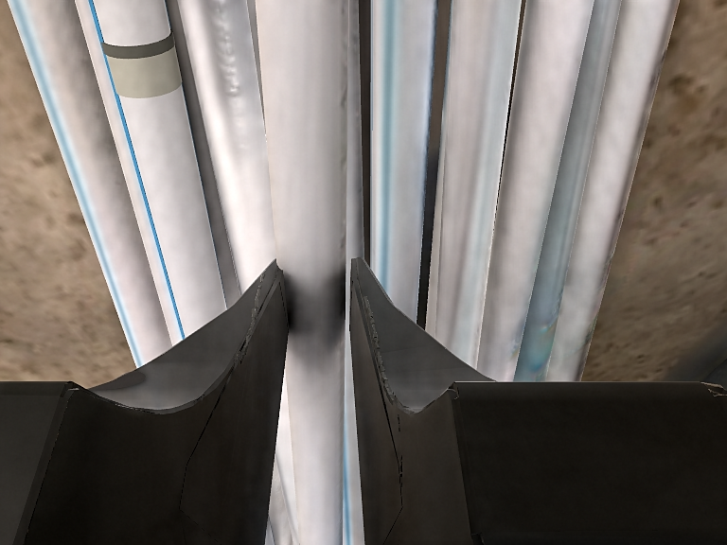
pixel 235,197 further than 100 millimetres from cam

yes

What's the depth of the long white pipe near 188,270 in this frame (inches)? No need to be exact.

7 inches

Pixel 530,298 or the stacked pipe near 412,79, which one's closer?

the stacked pipe near 412,79

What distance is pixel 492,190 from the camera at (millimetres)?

173 millimetres

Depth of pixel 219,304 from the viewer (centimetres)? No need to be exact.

20 centimetres

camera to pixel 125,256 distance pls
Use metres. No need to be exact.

0.20 metres

